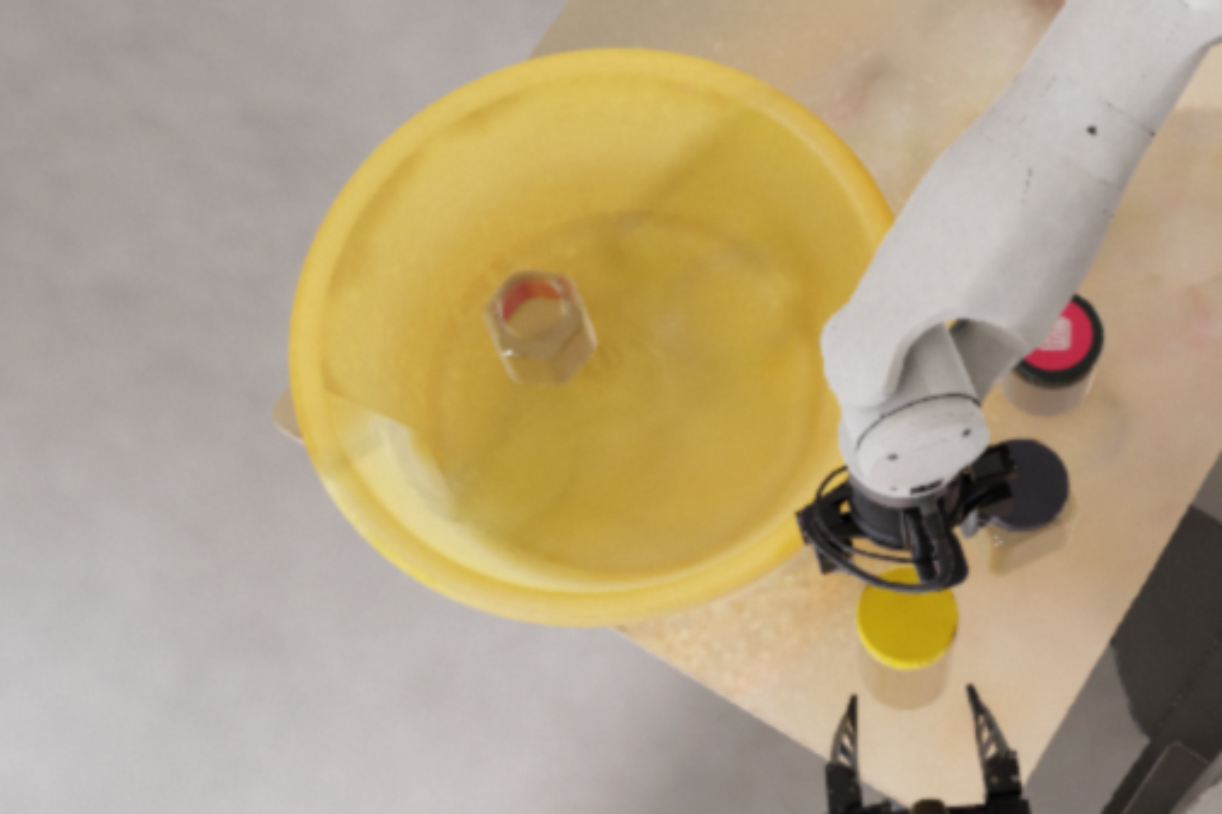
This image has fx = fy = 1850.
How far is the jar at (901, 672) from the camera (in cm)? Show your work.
True span ≈ 6.9 cm
Endpoints: (860, 670), (951, 675)
Apparent span = √((951 - 860)² + (675 - 670)²) = 91 px
Depth = focal length × true span / apparent span = 1850 × 6.9 / 91 = 140.3 cm
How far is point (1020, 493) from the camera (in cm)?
138.6
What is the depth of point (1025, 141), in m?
0.986
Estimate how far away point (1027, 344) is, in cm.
106.3
